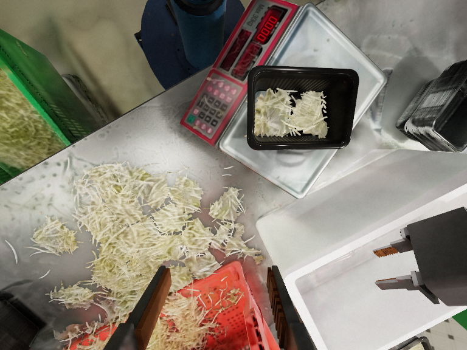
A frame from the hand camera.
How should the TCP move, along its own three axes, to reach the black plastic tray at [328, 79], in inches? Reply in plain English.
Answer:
The displacement from the fingertips to the black plastic tray at [328, 79] in the end-effector frame is 6.5 in right, 6.9 in up and 8.5 in forward.
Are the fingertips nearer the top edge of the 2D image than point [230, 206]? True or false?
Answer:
False.
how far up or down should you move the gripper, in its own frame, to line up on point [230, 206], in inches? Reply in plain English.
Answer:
The up/down move of the end effector in its own frame that lines it up with point [230, 206] is 4.1 in down.
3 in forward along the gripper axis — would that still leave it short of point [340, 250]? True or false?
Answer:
true
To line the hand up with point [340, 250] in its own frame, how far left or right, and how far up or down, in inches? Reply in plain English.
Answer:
To line the gripper up with point [340, 250] in its own frame, it should move 7.6 in right and 4.1 in down.
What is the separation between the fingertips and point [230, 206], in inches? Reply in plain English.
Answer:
Measured from the fingertips, point [230, 206] is 13.6 in away.
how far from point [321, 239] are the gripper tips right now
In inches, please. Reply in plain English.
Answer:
Distance from the claw tips to point [321, 239] is estimated at 11.0 in.
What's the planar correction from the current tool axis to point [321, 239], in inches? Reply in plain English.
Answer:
The alignment correction needed for point [321, 239] in the gripper's own frame is 7.0 in right and 4.2 in down.
